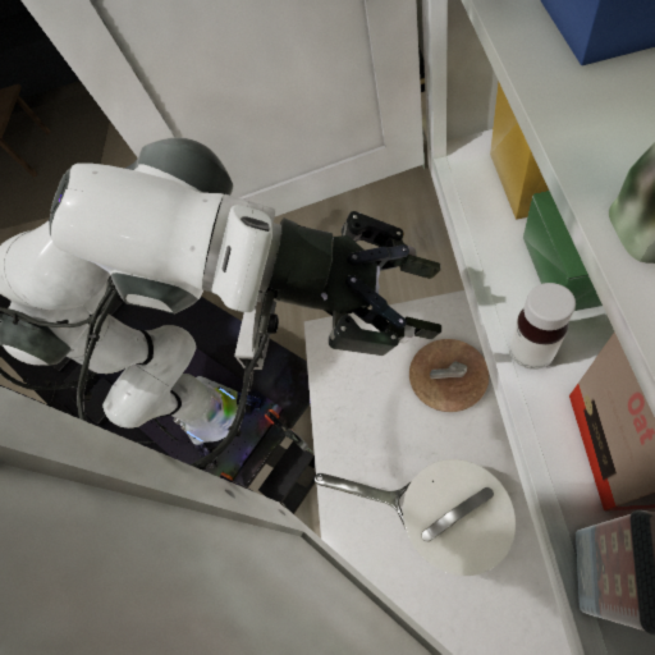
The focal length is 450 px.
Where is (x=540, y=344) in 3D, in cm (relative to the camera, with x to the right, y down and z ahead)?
(21.5, 1.7, 45.7)

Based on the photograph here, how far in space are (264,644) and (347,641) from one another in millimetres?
98

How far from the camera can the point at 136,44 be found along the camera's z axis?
48.4 cm

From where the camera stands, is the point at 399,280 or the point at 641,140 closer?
the point at 641,140

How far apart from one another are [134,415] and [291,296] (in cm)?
72.9

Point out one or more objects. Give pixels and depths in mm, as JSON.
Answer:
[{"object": "brown round trivet", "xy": [456, 393], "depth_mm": 1059}, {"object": "cream lid", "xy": [476, 521], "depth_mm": 835}, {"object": "small bottle", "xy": [536, 348], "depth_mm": 466}, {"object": "cream pot", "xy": [376, 495], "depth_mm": 901}]

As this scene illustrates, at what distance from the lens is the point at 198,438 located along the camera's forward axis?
1275 mm

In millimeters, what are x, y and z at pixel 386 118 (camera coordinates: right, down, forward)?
(83, -290, 629)

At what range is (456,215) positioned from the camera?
63.6 cm

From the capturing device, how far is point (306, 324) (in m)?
1.251

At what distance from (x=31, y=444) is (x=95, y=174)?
267mm

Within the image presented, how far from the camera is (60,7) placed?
17.24 inches

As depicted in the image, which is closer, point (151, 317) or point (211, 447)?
point (211, 447)

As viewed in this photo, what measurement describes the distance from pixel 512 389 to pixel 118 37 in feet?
1.863

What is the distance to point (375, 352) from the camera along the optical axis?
418 millimetres

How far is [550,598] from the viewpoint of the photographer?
851 mm

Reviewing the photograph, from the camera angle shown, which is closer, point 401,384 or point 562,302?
point 562,302

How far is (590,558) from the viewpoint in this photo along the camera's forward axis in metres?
0.383
